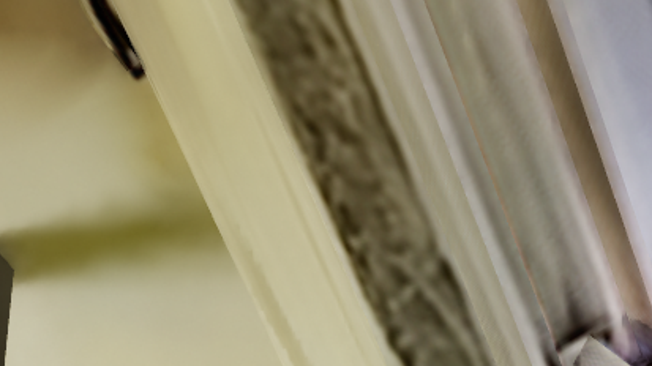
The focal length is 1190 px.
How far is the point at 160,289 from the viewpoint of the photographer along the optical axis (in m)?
1.277

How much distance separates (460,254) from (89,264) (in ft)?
3.402

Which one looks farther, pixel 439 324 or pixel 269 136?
pixel 269 136

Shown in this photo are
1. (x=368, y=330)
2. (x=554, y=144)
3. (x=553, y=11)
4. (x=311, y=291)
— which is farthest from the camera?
(x=311, y=291)

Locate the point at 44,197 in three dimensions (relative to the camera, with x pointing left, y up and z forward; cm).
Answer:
(28.9, -1.6, 122.9)

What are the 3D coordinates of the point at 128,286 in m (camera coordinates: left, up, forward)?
(0.210, -0.110, 1.268)

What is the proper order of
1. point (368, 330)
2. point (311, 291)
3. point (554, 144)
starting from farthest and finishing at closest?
point (311, 291) → point (368, 330) → point (554, 144)

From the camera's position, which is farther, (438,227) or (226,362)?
(226,362)

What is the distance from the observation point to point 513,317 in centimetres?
24.2

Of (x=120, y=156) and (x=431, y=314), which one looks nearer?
(x=431, y=314)

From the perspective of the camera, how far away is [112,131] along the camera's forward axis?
4.039 feet

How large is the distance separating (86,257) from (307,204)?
3.288ft

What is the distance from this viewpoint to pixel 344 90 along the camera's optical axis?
0.254 m

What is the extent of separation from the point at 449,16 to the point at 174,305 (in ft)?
3.528

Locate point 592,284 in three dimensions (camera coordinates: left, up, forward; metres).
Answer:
(-0.059, -0.022, 0.260)

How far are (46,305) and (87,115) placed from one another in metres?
0.206

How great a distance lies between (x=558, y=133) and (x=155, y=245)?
41.07 inches

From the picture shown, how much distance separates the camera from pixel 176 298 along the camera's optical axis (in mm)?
1283

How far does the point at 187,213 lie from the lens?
1.266 meters

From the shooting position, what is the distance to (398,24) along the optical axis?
0.225 meters

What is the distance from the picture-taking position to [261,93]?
0.886ft

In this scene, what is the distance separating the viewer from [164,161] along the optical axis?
4.099 feet

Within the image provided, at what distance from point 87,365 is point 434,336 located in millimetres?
1055
